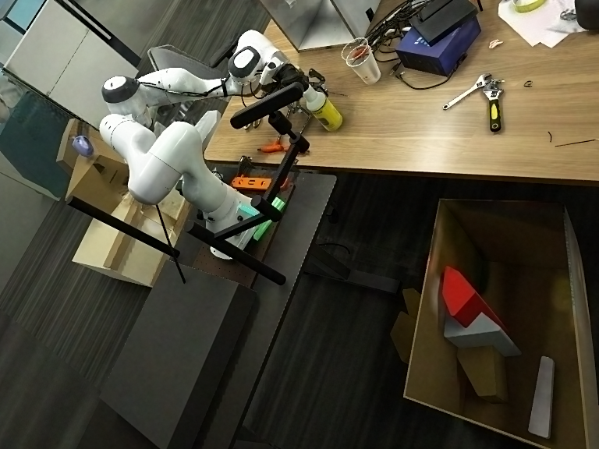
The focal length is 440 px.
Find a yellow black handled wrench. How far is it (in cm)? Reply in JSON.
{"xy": [494, 110], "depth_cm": 116.7}
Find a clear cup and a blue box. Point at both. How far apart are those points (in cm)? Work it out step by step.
Clear cup: pixel (356, 42), depth ≈ 144.5 cm
Blue box: pixel (448, 61), depth ≈ 130.4 cm
Difference across the image ≈ 27.6 cm
Depth difference = 144.5 − 130.4 = 14.1 cm
Total distance = √(difference across the image² + depth difference²) = √(27.6² + 14.1²) = 31.0 cm
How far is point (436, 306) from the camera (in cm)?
134.1
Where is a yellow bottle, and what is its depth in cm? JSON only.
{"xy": [315, 99], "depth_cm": 140.1}
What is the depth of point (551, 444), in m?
1.371
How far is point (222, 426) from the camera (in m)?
1.196
